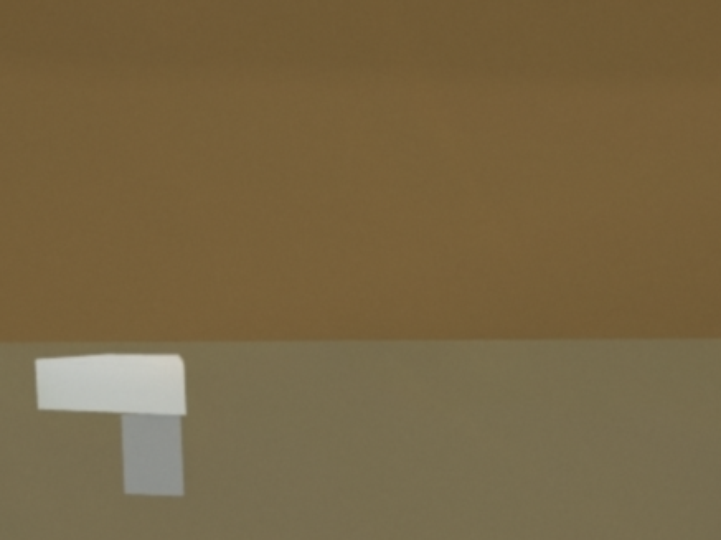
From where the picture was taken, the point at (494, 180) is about 85 centimetres away.
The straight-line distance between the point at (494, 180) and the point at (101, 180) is 6 centimetres.
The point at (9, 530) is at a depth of 88 centimetres.
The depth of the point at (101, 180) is 85 centimetres.
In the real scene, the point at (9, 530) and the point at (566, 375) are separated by 9 centimetres, point to point.
